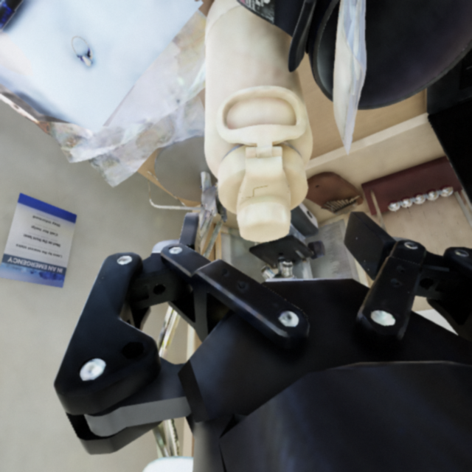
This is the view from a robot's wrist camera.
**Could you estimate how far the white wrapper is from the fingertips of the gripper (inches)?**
About 4.8 in

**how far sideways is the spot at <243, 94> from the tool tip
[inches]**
0.5 in left

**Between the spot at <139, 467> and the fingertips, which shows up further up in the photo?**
The fingertips

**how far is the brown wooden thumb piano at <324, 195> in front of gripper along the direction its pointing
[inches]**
About 14.5 in

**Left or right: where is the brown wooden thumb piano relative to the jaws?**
Right

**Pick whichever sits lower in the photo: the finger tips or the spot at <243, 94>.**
The finger tips

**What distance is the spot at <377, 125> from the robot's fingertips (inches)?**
About 15.4 in

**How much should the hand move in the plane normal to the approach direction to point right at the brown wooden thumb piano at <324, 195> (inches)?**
7.1 in right and 5.1 in down

